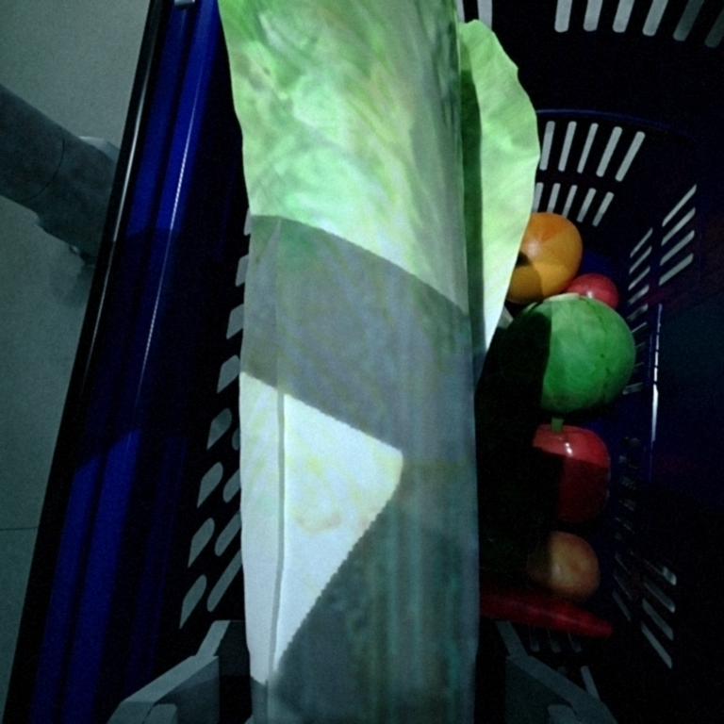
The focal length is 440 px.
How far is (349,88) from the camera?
113mm

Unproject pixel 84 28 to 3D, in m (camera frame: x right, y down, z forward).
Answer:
(-0.483, -0.579, 0.766)

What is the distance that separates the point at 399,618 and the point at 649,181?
0.360 meters

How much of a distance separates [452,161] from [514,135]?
79 millimetres

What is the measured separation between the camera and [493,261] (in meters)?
0.168

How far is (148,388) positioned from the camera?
18.4 centimetres

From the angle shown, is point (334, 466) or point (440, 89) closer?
point (334, 466)

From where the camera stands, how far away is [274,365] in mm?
113

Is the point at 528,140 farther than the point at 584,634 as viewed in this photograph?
No

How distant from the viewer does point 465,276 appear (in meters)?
0.132

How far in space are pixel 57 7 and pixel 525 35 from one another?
3.134 ft

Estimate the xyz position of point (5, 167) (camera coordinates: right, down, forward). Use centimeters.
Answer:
(-38.5, -21.0, 47.6)

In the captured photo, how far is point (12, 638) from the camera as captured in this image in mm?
609

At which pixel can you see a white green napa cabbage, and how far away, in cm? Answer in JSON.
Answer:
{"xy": [422, 139], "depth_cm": 12.0}

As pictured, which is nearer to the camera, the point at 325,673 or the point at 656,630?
the point at 325,673

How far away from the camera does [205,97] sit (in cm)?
19.9

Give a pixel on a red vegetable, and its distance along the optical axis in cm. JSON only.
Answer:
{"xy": [548, 450], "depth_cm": 36.8}

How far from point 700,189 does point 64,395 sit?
0.767 metres

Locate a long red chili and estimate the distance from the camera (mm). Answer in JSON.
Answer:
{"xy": [535, 602], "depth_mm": 338}

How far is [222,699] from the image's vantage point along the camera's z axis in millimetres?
119
